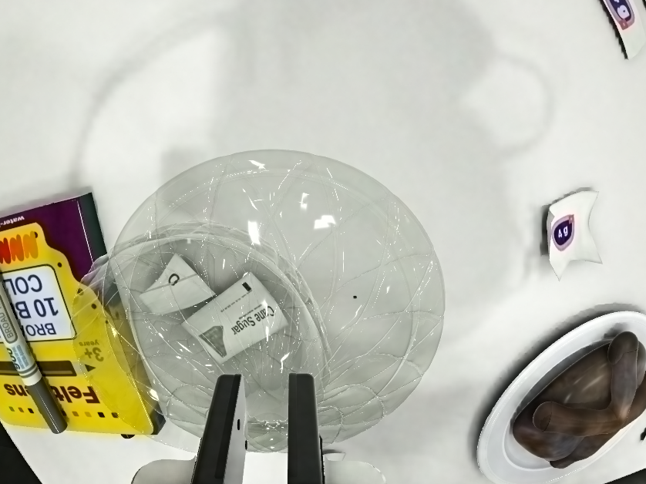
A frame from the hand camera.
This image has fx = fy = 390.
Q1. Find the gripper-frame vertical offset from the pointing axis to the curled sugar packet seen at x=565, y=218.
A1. Up by 3 cm

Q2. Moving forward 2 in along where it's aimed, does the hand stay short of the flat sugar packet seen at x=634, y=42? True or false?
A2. True

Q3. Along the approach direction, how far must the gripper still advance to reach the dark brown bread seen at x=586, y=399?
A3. ~8 cm

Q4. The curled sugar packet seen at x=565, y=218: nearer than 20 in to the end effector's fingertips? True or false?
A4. True

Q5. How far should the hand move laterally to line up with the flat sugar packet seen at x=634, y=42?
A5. Right by 21 cm

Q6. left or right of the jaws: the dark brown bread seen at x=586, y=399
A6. Right

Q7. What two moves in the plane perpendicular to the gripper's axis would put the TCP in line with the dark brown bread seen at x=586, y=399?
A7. Right by 21 cm, down by 9 cm

